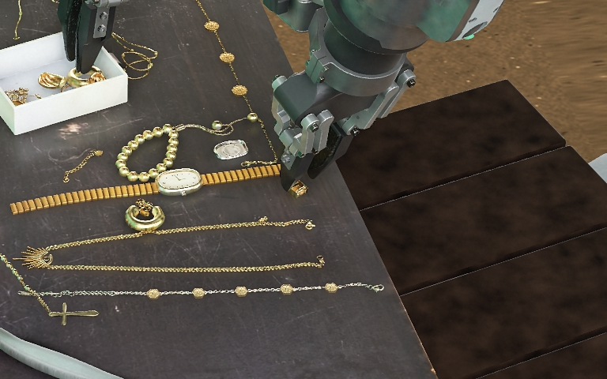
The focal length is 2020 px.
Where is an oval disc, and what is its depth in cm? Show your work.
Location: (228, 152)
Edges: (215, 153), (246, 146)
Apparent size = √((246 - 215)² + (153 - 146)²) = 32 px
Physical size ≈ 2.2 cm
Depth = focal length × physical size / apparent size = 2020 × 2.2 / 32 = 138.9 cm
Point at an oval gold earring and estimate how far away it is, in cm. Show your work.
Location: (44, 80)
Edges: (38, 78), (64, 84)
Apparent size = √((64 - 38)² + (84 - 78)²) = 27 px
Physical size ≈ 1.9 cm
Depth = focal length × physical size / apparent size = 2020 × 1.9 / 27 = 142.1 cm
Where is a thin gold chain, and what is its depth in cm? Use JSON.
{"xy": [138, 54], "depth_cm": 143.8}
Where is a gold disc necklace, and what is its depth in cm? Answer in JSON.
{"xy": [243, 92], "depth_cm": 141.3}
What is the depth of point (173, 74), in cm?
142.9
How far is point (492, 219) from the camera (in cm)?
170.6
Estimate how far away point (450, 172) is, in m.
1.751
